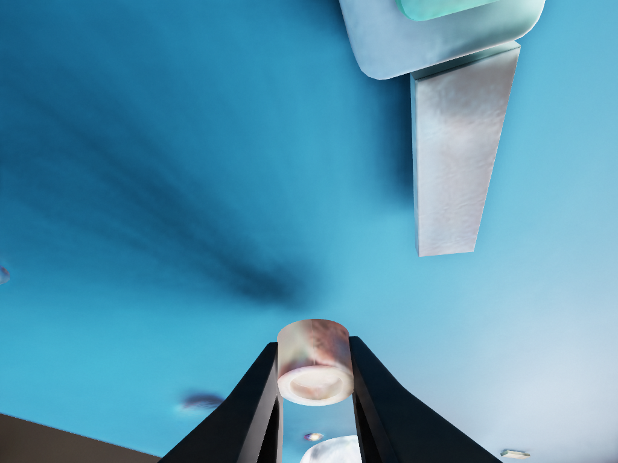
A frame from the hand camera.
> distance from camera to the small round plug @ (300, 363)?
Roughly 9.7 centimetres from the viewpoint.
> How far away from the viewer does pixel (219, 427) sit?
The depth is 6.7 centimetres.
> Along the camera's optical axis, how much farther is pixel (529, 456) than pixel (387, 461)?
16.8 centimetres farther.
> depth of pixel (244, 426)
6.7 centimetres, roughly.
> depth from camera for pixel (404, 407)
About 6.9 centimetres from the camera.
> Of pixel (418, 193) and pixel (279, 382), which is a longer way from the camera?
That would be pixel (279, 382).
